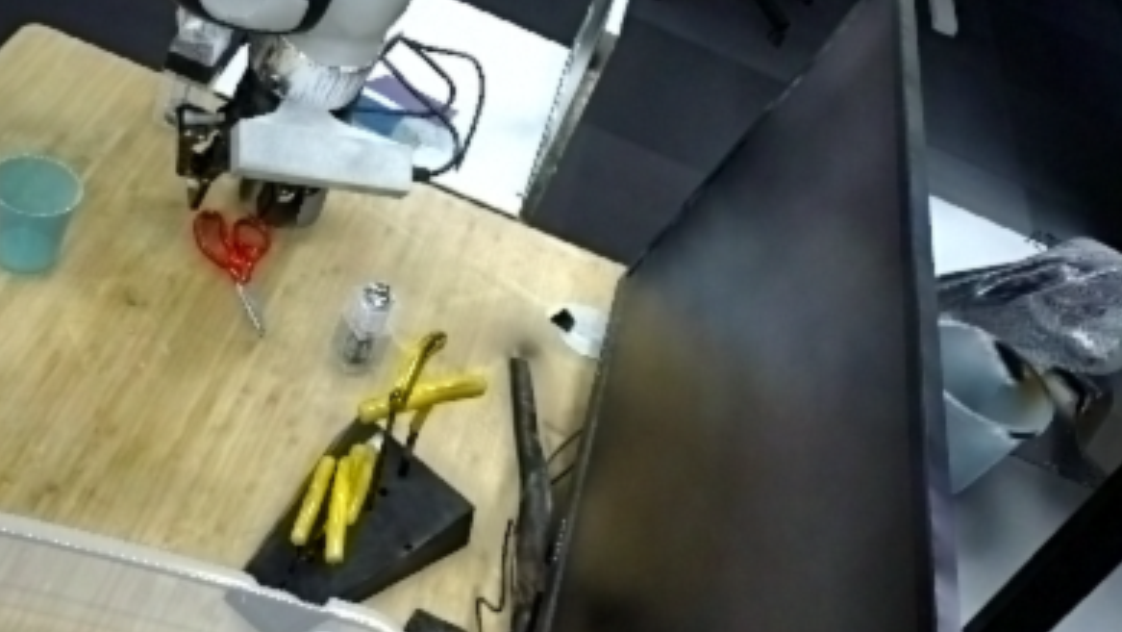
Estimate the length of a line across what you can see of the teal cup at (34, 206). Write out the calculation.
True span ≈ 10.2 cm
Edge pixels: (34, 155), (34, 274)
Span in pixels = 274 - 155 = 119 px
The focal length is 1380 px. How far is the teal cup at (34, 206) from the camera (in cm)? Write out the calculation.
Depth = focal length × true span / span in pixels = 1380 × 10.2 / 119 = 118.3 cm
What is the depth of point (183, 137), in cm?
105.2
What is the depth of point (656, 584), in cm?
88.2
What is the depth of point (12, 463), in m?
1.06
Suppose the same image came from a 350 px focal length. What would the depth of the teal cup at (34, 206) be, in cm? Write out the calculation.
Depth = focal length × true span / span in pixels = 350 × 10.2 / 119 = 30.0 cm
